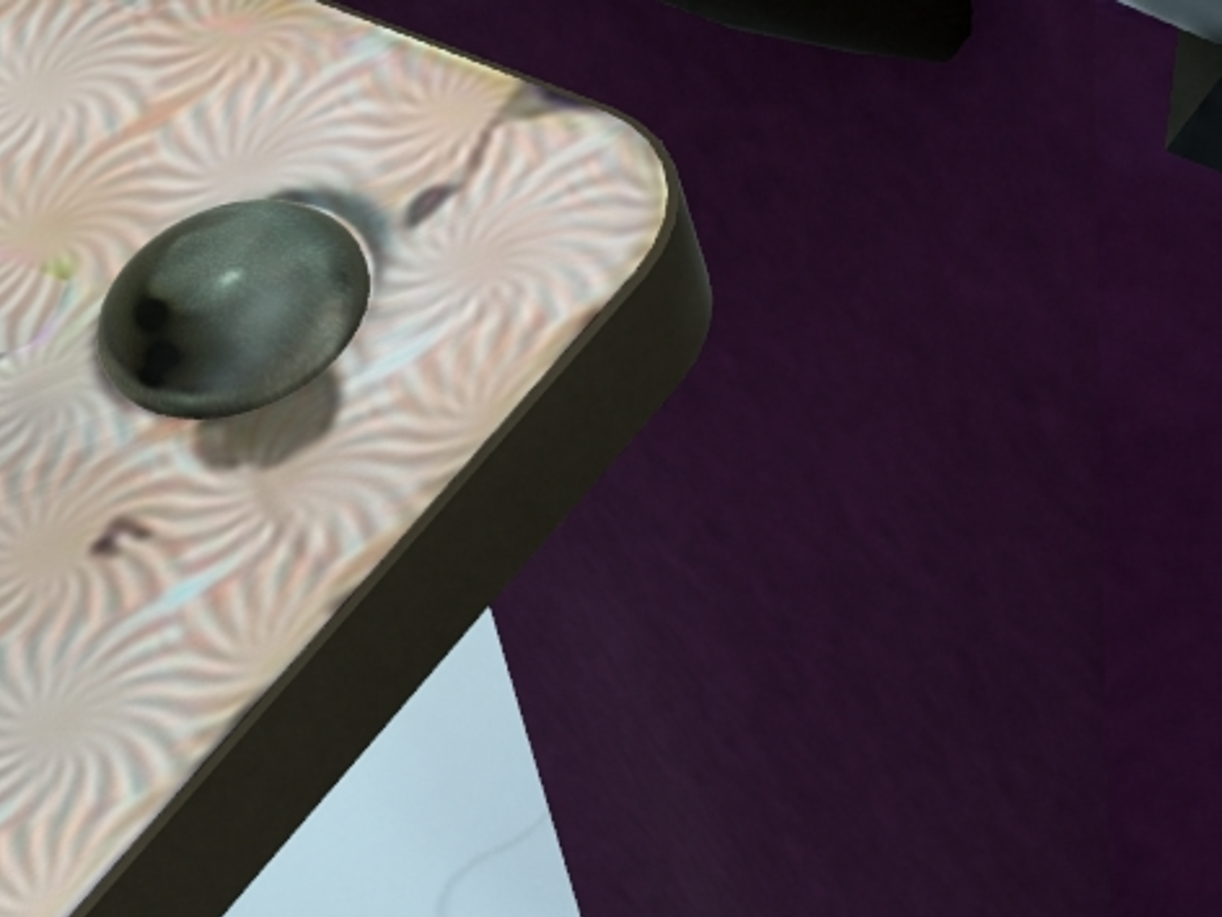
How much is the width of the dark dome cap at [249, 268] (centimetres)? That'd be about 3.1 cm.
